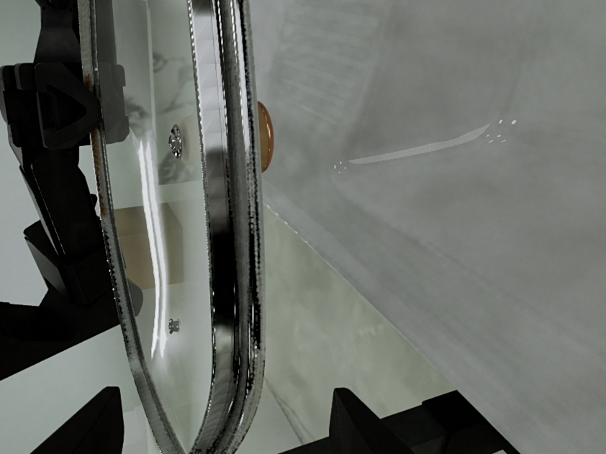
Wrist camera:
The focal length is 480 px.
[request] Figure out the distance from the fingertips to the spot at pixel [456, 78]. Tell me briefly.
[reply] The spot at pixel [456, 78] lies roughly 38.5 centimeters from the fingertips.
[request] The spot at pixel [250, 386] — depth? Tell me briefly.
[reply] In this image, the depth of the spot at pixel [250, 386] is roughly 11.7 centimeters.
